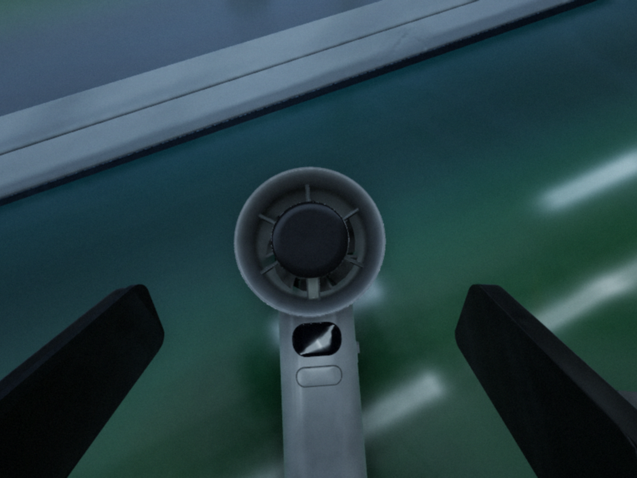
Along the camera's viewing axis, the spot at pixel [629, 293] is 5.3 in out.
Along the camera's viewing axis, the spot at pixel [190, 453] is 4.5 in out.
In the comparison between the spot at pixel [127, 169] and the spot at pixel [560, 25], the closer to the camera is the spot at pixel [127, 169].
